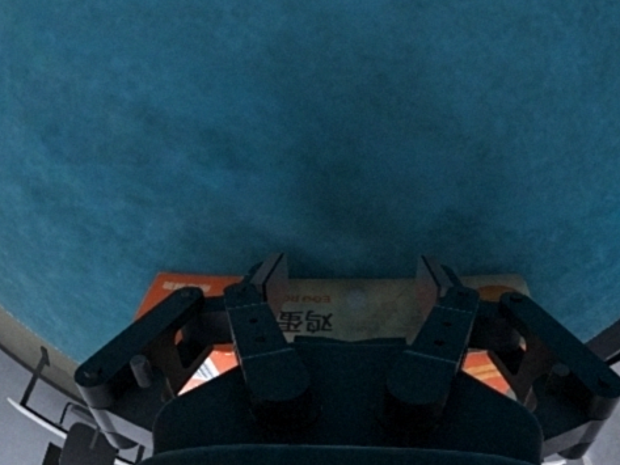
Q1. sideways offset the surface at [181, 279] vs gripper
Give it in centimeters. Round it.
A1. Relative to the jaws, the side-to-side position of the surface at [181, 279] is 10 cm left.

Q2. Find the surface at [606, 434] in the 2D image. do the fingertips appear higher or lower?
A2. The fingertips are higher in the 2D image.

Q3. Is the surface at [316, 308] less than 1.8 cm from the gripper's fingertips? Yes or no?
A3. No.

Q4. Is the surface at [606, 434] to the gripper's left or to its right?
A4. With respect to the fingers, the surface at [606, 434] is located on the right.

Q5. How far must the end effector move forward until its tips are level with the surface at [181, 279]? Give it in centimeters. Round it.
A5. The remaining forward travel before the fingers are even with the surface at [181, 279] is 2 cm.

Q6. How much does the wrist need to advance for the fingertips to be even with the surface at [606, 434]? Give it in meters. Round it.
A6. Ignoring sideways offset, the surface at [606, 434] is ahead of the fingertips along the gripper's axis by 0.03 m.

